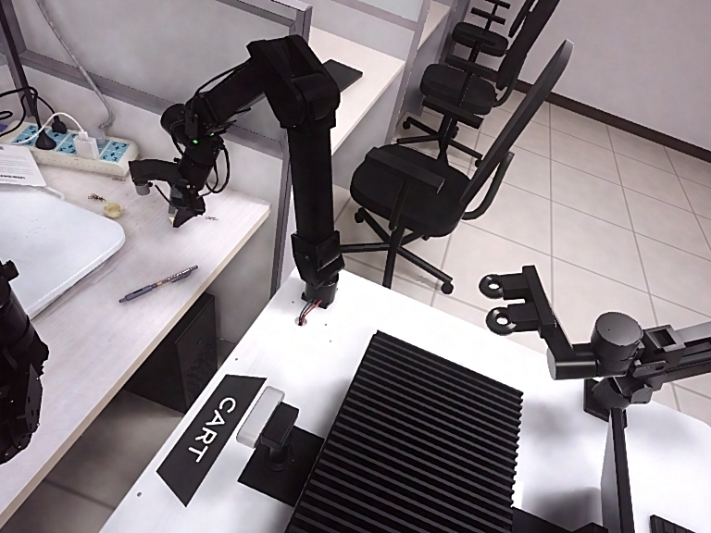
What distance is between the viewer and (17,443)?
39.6 cm

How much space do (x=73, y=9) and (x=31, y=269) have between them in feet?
1.739

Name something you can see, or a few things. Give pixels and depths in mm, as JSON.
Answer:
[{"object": "pen", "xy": [131, 296], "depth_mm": 779}]

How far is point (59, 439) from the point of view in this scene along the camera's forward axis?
614 mm

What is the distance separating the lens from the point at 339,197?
236.6 cm

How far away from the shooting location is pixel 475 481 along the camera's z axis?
52.4 cm

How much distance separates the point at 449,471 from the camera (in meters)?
0.527

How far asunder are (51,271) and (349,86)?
3.856ft

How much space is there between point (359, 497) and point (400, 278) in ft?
5.127

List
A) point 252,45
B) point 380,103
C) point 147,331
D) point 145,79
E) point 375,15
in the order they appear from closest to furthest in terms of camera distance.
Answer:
point 252,45, point 147,331, point 145,79, point 375,15, point 380,103

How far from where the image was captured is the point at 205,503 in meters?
0.574

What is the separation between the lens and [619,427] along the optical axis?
53.4 centimetres

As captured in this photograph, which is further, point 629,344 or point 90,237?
point 90,237

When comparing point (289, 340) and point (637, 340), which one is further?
point (289, 340)

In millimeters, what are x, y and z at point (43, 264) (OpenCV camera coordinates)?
(-496, -4, 735)

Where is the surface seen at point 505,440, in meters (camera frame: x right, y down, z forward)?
(0.199, 0.229, 0.555)

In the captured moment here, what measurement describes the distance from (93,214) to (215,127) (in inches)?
11.37

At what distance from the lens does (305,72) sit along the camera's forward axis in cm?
64.6
